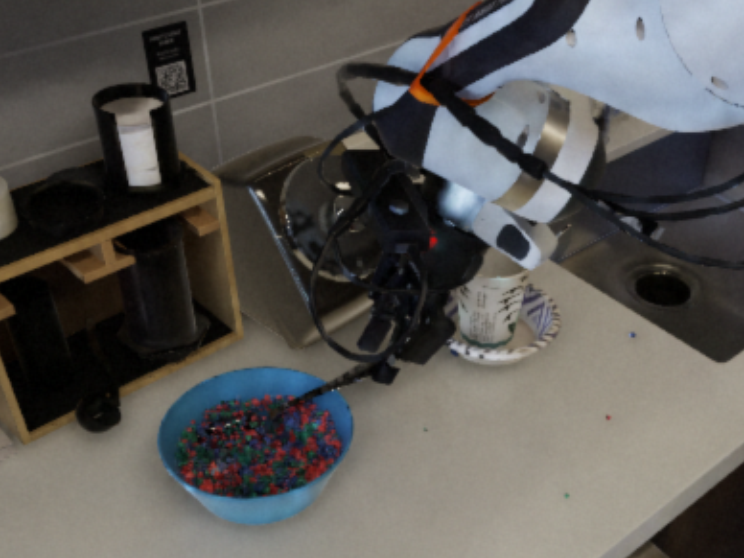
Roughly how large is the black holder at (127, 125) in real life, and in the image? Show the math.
Actual span ≈ 10.9 cm
Edges: (132, 82), (147, 197)
Span in the image = √((147 − 132)² + (197 − 82)²) = 116 px
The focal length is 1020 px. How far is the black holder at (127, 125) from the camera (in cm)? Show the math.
Depth = focal length × actual span / span in the image = 1020 × 10.9 / 116 = 95.8 cm
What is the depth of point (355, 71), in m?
0.73
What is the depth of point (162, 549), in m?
0.91
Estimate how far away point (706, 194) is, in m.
0.60
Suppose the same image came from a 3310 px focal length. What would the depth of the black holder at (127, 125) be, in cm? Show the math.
Depth = focal length × actual span / span in the image = 3310 × 10.9 / 116 = 311.0 cm
